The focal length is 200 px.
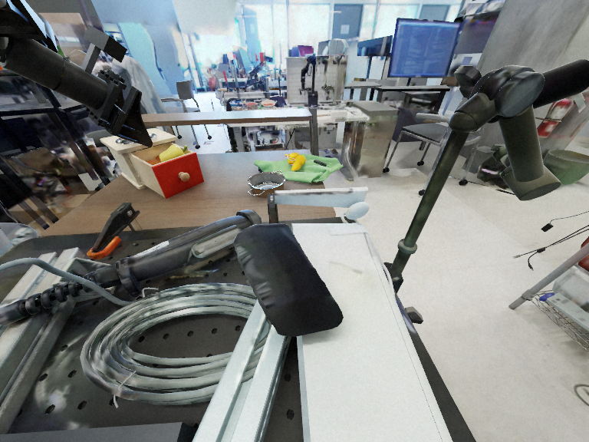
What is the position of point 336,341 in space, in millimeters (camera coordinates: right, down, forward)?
(27, 78, 131)

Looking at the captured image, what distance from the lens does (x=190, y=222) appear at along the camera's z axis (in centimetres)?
44.2

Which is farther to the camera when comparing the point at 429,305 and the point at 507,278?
the point at 507,278

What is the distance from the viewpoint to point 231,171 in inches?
25.48

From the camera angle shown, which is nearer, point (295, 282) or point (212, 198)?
point (295, 282)

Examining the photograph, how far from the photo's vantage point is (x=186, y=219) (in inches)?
17.69

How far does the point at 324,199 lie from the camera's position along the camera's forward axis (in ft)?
0.653

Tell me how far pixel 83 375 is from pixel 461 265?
1601 mm

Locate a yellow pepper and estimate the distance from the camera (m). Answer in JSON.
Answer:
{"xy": [173, 150], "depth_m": 0.513}

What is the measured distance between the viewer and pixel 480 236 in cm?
141.9

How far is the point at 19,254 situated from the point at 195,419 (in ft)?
1.369

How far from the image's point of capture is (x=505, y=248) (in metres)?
1.332

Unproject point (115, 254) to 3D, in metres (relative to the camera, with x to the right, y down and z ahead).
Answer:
(-0.277, 0.052, 0.310)

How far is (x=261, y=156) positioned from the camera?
74.4 cm

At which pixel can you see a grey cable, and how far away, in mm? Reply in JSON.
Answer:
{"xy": [64, 274], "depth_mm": 189}

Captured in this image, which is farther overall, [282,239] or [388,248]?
[388,248]

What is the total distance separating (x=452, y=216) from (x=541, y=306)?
757 millimetres

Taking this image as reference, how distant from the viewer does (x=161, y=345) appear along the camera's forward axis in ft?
0.686

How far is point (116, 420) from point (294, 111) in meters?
0.829
